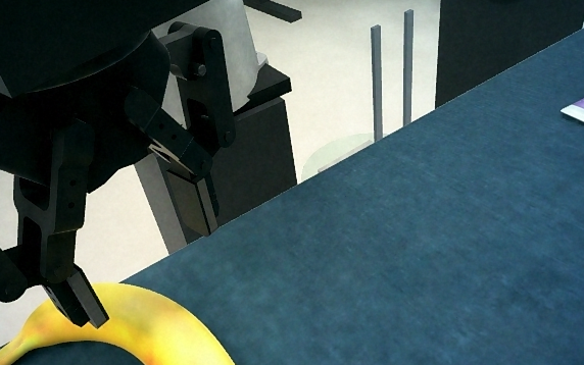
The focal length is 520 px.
1. Estimate how far from the lens the spot at x=568, y=165 is. Use inches. Reply in plain English.
From where the picture was taken, the spot at x=568, y=165 is about 15.4 inches away.
2. How much distance separates the camera from the spot at x=173, y=33, in inches? Reply in plain English.
The spot at x=173, y=33 sits 9.2 inches from the camera.
3. What distance is the spot at x=50, y=327 from the camera at, in inches? Reply in plain English.
The depth of the spot at x=50, y=327 is 11.9 inches.
4. What distance is the spot at x=368, y=290 from the camera at, in inches? Reply in plain English.
The spot at x=368, y=290 lies at roughly 12.7 inches from the camera.
5. Could you estimate how far the spot at x=38, y=228 is from the camera, in inches? Reply in plain English.
The spot at x=38, y=228 is at a depth of 8.5 inches.
6. please estimate depth for the spot at x=55, y=111
Use inches. Reply in plain English.
The spot at x=55, y=111 has a depth from the camera of 7.4 inches.
